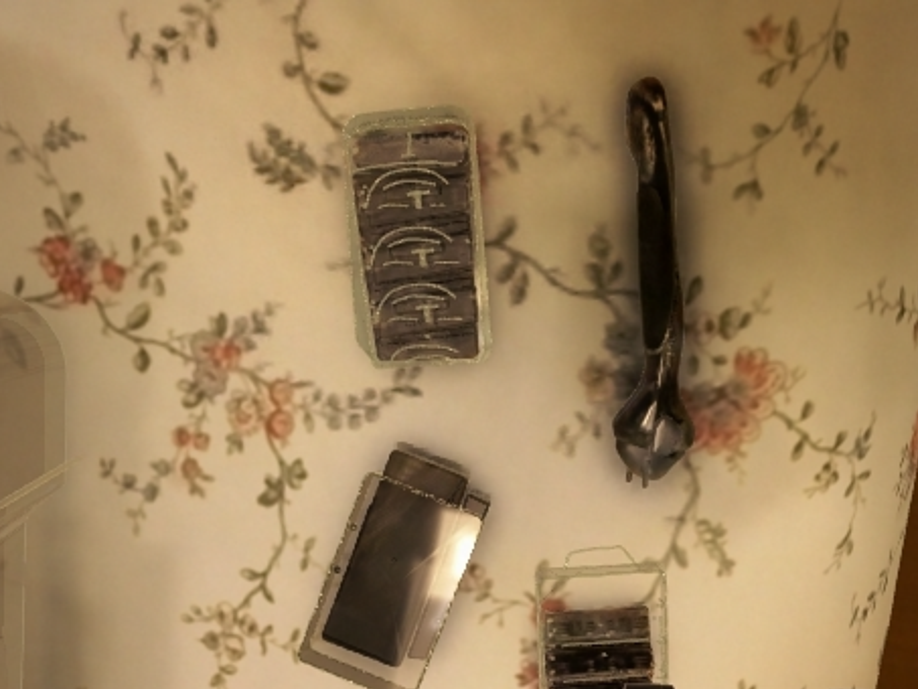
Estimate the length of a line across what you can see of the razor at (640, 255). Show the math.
Actual span ≈ 12.6 cm
Endpoints: (628, 91), (657, 479)
Span in the image = √((657 - 628)² + (479 - 91)²) = 389 px
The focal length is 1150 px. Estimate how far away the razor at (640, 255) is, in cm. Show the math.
Depth = focal length × actual span / span in the image = 1150 × 12.6 / 389 = 37.2 cm
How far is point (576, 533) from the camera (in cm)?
40.4
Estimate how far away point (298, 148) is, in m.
0.380
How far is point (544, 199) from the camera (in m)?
0.382
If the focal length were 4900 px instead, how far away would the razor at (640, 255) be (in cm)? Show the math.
Depth = focal length × actual span / span in the image = 4900 × 12.6 / 389 = 158.7 cm
